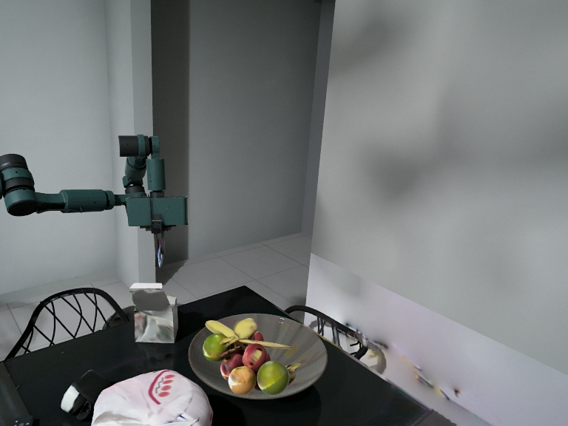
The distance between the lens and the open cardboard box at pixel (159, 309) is 3.9ft.
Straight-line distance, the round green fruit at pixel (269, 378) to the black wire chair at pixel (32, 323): 2.9ft.
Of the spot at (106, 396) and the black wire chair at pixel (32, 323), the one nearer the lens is the spot at (106, 396).
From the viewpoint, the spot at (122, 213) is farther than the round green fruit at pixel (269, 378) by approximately 6.5ft.
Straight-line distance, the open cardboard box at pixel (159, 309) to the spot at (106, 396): 1.2ft.
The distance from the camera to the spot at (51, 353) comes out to 3.8ft.
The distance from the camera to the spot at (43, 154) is 8.8ft.
